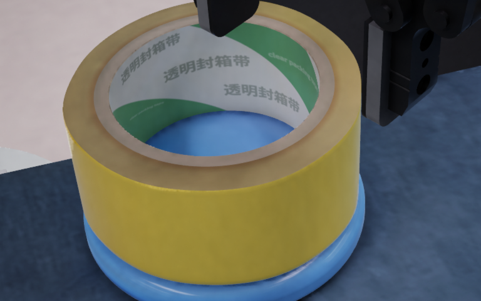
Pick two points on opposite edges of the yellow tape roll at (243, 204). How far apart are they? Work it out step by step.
Real size ≈ 10.1 cm
Edge pixels: (68, 146), (360, 140)
Size in the image = sqrt((360 - 68)^2 + (146 - 140)^2) = 292 px
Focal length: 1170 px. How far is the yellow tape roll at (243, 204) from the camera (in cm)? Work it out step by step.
Distance from the camera = focal length * real size / size in the image = 1170 * 10.1 / 292 = 40.5 cm
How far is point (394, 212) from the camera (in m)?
0.46
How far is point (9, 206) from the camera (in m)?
0.47
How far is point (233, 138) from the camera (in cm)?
47.0
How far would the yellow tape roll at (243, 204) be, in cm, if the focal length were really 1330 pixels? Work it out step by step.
Distance from the camera = focal length * real size / size in the image = 1330 * 10.1 / 292 = 46.0 cm
